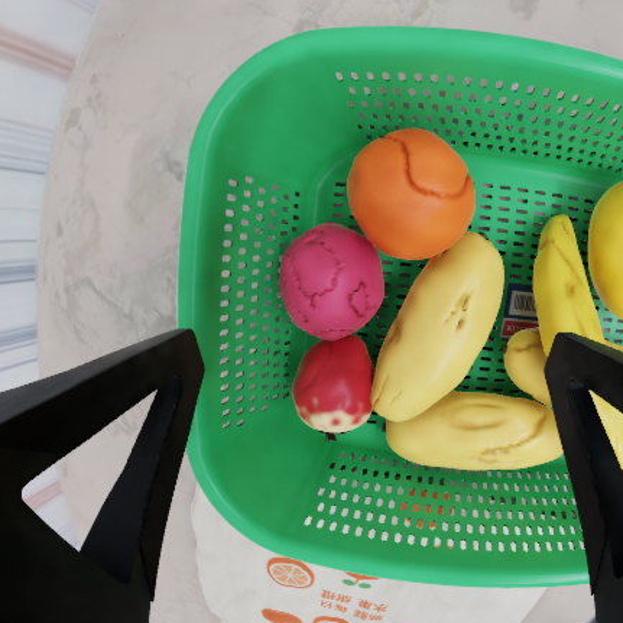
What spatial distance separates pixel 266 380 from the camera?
0.225 metres

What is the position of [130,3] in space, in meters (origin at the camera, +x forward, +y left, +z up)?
(0.278, 0.220, 0.332)

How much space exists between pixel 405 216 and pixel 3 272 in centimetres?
47.7

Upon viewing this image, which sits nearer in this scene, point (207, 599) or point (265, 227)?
point (265, 227)

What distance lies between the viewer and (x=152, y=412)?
77mm

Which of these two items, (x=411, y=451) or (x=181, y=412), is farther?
(x=411, y=451)

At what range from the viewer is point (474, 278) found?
0.580ft

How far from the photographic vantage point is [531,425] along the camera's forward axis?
17.9cm

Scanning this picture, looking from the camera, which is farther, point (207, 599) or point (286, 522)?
point (207, 599)

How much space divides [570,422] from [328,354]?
15.2cm

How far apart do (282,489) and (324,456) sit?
4.4cm

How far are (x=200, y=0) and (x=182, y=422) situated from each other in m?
0.366

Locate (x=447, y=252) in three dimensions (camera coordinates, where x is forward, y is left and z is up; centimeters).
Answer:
(18.8, -7.3, 3.2)

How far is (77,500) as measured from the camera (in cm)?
42.3

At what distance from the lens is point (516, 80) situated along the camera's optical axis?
0.385ft

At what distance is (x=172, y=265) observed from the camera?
290 mm

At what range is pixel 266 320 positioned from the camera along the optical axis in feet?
0.712

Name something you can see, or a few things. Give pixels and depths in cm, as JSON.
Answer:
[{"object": "green plastic basket", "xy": [275, 474], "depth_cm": 21.3}, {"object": "yellow fake mango", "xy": [412, 354], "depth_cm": 18.8}, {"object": "orange fake fruit", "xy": [395, 198], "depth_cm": 15.6}, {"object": "yellow curved fake banana", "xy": [554, 312], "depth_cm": 15.3}, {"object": "red fake fruit", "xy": [336, 398], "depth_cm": 20.2}]
